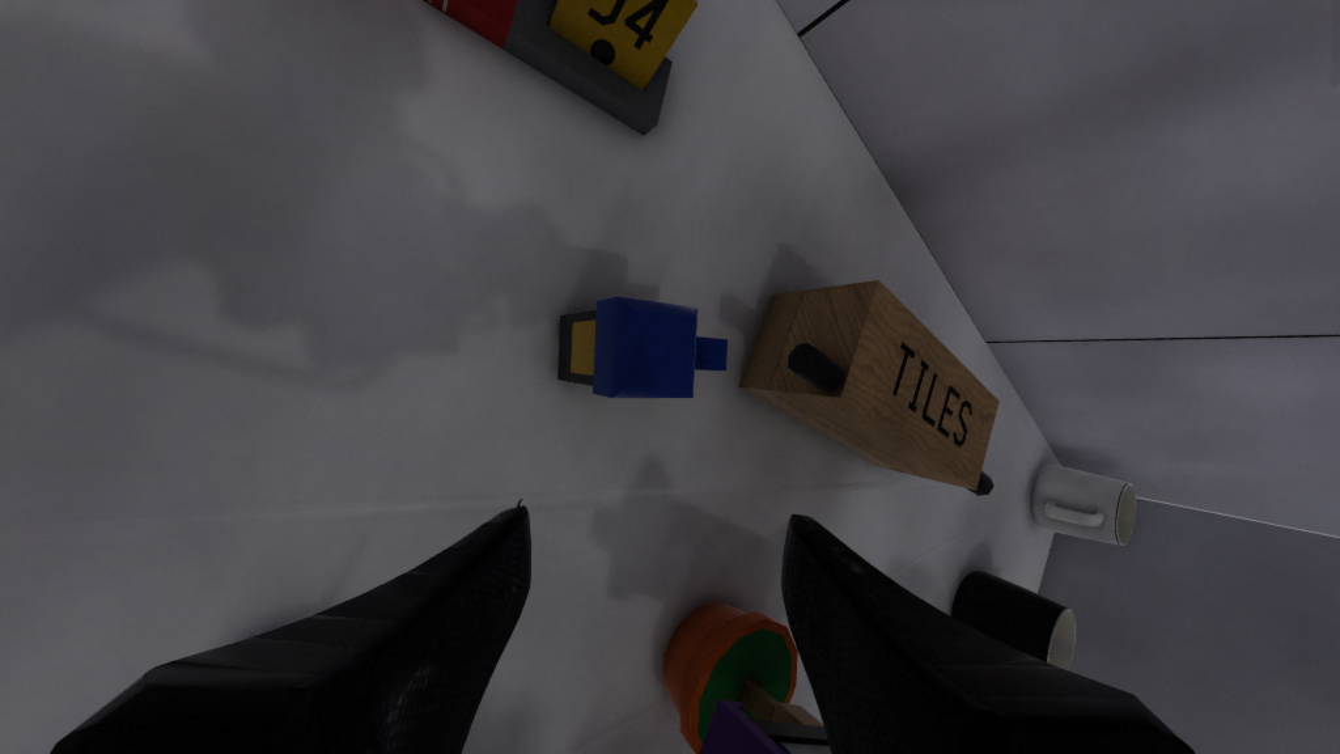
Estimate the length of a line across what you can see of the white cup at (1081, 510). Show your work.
True span ≈ 8.8 cm
Edge pixels: (1076, 536), (1090, 472)
Span in pixels = sqrt((1090 - 1076)^2 + (536 - 472)^2) = 66 px
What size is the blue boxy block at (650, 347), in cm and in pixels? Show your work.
True span ≈ 9.1 cm
Edge pixels: (559, 347), (727, 347)
Span in pixels = 727 - 559 = 168 px
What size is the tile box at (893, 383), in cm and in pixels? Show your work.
True span ≈ 20.4 cm
Edge pixels: (767, 309), (989, 439)
Span in pixels = sqrt((989 - 767)^2 + (439 - 309)^2) = 257 px
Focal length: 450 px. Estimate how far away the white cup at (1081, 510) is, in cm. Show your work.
Distance from the camera = focal length * true span / span in pixels = 450 * 8.8 / 66 = 60.0 cm
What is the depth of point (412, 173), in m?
0.209
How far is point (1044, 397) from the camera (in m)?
0.568
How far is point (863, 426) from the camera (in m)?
0.294
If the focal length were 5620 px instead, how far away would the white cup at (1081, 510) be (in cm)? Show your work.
Distance from the camera = focal length * true span / span in pixels = 5620 * 8.8 / 66 = 749.3 cm
